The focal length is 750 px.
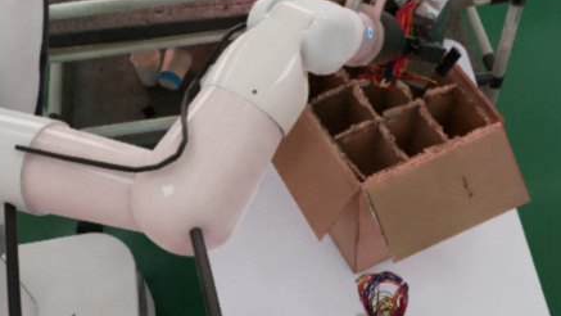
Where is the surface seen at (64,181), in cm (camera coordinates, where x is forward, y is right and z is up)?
(69.1, -19.9, -2.2)

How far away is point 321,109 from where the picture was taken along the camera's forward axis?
1.296m

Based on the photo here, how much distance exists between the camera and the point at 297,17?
72.0 centimetres

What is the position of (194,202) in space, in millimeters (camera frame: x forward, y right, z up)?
(646, -74, -38)

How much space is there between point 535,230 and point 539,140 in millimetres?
312

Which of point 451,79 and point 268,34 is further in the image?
point 451,79

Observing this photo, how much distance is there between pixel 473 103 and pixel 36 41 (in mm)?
699

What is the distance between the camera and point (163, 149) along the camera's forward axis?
670 mm

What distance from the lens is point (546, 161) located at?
2169 mm

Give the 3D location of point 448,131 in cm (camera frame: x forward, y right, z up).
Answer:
(136.2, 30.4, 4.8)

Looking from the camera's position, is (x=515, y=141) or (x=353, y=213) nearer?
(x=353, y=213)

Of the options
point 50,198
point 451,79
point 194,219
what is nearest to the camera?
point 194,219

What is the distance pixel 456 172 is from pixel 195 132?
62.1 centimetres

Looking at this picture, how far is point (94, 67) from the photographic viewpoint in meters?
1.989

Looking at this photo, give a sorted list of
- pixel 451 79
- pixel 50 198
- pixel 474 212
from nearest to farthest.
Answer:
pixel 50 198, pixel 474 212, pixel 451 79

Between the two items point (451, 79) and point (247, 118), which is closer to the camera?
point (247, 118)

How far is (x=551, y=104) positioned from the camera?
7.515 ft

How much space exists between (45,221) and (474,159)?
1.385m

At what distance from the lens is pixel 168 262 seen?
204.5cm

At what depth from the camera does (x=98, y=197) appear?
68.4 centimetres

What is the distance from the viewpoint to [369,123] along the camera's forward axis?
1.229 metres

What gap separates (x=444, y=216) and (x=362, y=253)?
20.6 centimetres

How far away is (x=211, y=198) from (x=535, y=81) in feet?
6.297
